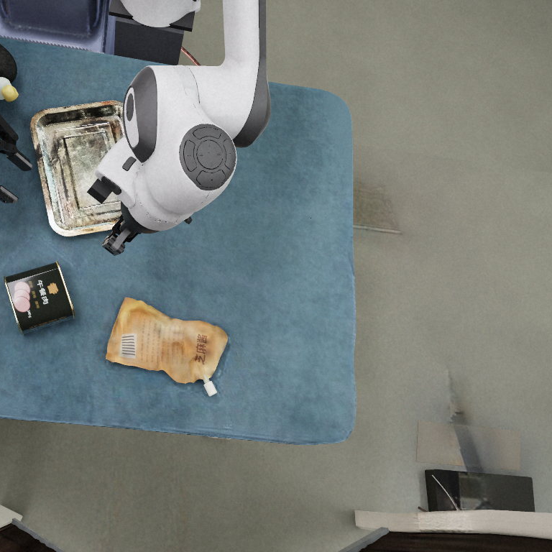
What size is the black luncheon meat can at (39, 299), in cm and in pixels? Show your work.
Physical size: about 9.5 cm
Endpoints: (30, 269), (48, 325)
Apparent size = sqrt((48 - 30)^2 + (325 - 269)^2) = 59 px
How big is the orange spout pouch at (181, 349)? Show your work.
Physical size: about 18.5 cm
Endpoints: (113, 327), (218, 361)
Apparent size = sqrt((218 - 113)^2 + (361 - 327)^2) = 110 px
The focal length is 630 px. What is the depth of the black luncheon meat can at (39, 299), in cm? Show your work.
Depth = focal length * physical size / apparent size = 630 * 9.5 / 59 = 101.4 cm
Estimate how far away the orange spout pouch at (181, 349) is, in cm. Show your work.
Depth = focal length * physical size / apparent size = 630 * 18.5 / 110 = 106.0 cm
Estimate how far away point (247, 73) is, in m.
0.750
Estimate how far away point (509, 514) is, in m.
1.026
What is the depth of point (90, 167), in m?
1.147
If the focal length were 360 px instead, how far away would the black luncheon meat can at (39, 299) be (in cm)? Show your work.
Depth = focal length * physical size / apparent size = 360 * 9.5 / 59 = 58.0 cm
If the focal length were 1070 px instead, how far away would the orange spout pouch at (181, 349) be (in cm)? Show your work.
Depth = focal length * physical size / apparent size = 1070 * 18.5 / 110 = 180.0 cm
